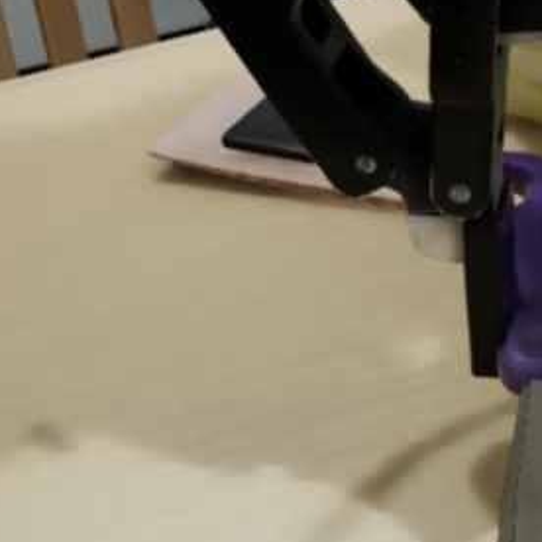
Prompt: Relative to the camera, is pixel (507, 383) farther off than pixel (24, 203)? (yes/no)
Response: No

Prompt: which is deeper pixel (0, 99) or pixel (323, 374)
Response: Pixel (0, 99)

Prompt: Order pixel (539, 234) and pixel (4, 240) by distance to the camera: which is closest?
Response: Pixel (539, 234)

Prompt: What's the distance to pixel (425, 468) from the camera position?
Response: 38.0 cm

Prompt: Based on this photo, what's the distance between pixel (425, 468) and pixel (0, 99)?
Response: 33.1 cm

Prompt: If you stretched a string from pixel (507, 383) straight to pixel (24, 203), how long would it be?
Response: 28.6 cm

